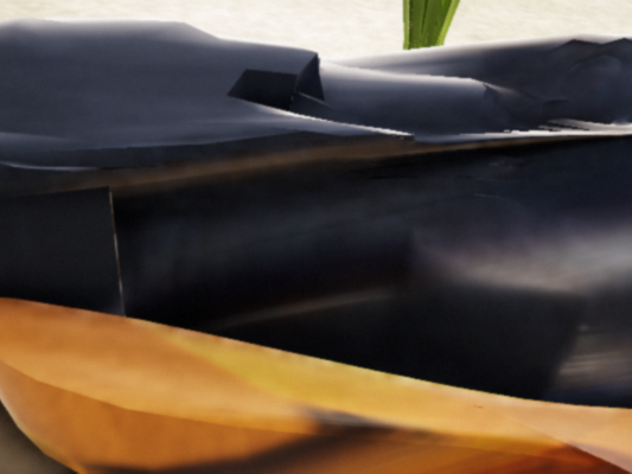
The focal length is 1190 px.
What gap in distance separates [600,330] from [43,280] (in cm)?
13.9

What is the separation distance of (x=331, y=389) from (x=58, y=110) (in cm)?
9.4

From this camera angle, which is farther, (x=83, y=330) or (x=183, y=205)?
(x=183, y=205)

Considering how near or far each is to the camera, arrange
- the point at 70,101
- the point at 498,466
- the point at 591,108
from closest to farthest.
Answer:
the point at 498,466 → the point at 70,101 → the point at 591,108

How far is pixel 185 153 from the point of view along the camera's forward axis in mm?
277

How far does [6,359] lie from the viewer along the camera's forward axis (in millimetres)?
273

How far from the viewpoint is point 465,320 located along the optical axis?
0.308m

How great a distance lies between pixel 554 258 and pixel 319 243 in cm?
6.2

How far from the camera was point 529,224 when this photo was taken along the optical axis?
299mm

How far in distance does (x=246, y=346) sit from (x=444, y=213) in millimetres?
62

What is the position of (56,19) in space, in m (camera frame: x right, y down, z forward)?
(-0.070, -0.059, 0.322)

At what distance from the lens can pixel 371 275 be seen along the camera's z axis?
0.317 m

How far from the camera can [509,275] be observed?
11.71 inches

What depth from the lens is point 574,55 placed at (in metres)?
0.310

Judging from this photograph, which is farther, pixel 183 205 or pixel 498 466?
pixel 183 205

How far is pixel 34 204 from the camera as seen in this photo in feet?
0.958

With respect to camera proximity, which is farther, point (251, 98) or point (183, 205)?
point (183, 205)

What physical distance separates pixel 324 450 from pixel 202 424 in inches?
1.09

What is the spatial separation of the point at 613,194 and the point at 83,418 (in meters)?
0.138

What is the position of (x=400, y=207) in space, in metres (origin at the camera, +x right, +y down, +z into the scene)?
(0.022, -0.008, 0.308)

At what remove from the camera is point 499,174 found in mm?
301

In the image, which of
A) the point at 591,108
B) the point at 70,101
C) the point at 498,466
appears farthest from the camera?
the point at 591,108

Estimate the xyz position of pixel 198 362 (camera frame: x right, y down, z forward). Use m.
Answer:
(-0.027, 0.029, 0.279)
